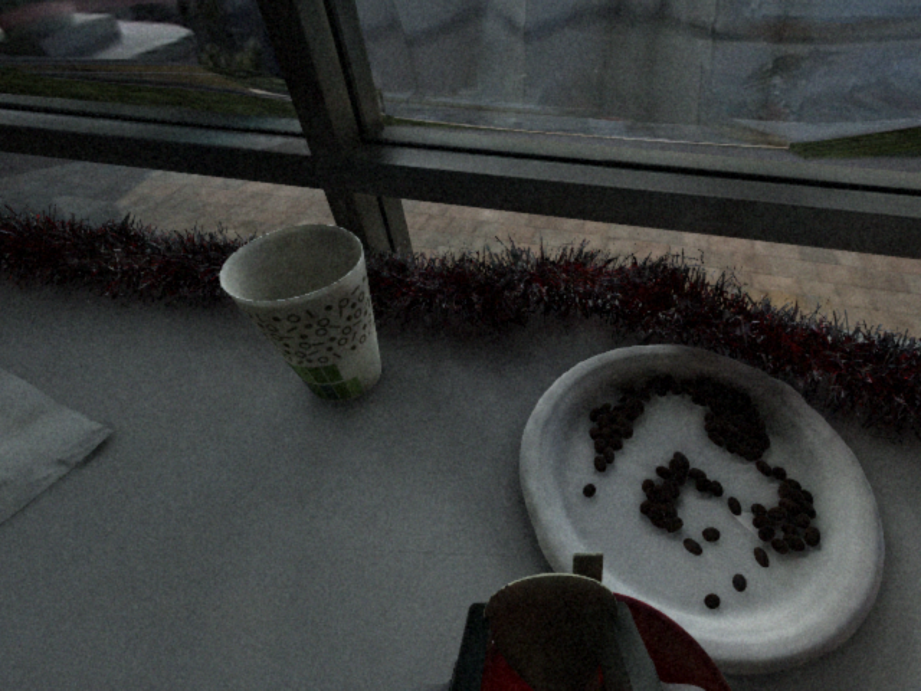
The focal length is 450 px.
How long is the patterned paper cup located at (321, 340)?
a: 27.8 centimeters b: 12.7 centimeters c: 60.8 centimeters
b
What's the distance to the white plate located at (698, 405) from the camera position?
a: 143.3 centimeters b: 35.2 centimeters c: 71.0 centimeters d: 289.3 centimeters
b
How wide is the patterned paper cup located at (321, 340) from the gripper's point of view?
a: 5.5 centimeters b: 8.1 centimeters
b
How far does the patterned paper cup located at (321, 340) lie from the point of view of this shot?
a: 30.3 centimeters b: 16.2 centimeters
a
